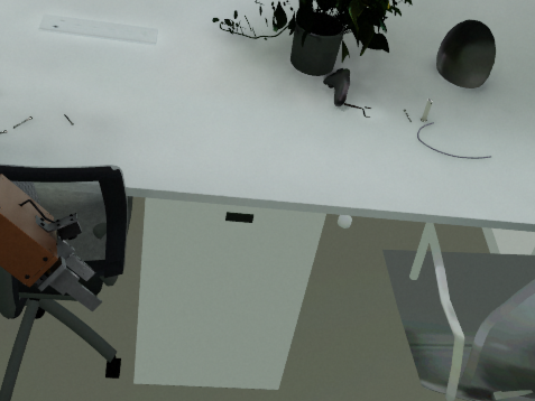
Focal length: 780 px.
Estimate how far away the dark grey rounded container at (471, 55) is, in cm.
213.4
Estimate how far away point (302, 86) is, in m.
2.032
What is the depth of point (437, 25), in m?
2.443
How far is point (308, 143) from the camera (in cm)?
185.6
